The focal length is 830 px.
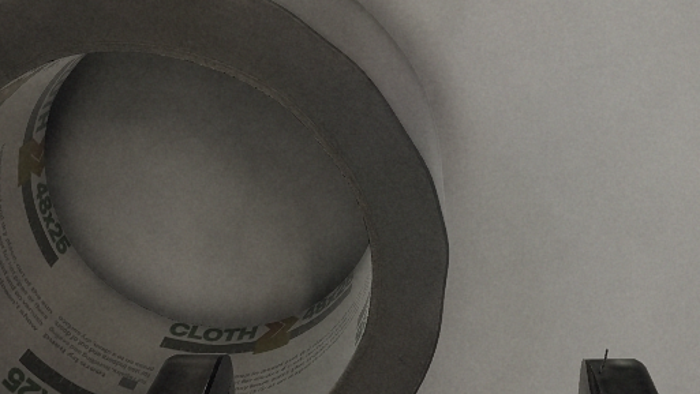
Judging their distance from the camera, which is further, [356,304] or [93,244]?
[93,244]

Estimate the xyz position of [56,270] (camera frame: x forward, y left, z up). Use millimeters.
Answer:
(188, 64, -16)

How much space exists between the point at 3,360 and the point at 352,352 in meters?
0.065

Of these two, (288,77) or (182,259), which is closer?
(288,77)

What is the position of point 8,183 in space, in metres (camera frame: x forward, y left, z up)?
(0.174, 0.068, 0.003)

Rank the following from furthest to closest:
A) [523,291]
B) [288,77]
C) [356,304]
[523,291], [356,304], [288,77]

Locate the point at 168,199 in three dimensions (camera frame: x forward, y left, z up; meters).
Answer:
(0.193, 0.041, -0.001)

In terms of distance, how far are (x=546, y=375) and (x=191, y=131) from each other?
102 mm

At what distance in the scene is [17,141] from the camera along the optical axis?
0.173 m

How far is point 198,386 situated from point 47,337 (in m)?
0.097

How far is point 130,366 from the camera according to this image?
18.2 cm

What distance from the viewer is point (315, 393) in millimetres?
156

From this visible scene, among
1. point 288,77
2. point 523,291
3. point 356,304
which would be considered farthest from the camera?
point 523,291

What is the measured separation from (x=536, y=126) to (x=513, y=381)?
65 millimetres

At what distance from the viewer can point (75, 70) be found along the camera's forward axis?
0.604 feet

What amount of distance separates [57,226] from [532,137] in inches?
4.28

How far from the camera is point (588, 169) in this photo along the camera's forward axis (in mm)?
183

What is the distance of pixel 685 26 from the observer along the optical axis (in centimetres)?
17.0

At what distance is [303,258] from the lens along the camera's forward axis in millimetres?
196

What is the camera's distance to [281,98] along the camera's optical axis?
5.18 inches

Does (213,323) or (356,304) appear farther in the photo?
(213,323)

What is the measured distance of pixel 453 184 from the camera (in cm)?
18.7

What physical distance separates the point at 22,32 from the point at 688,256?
146 mm
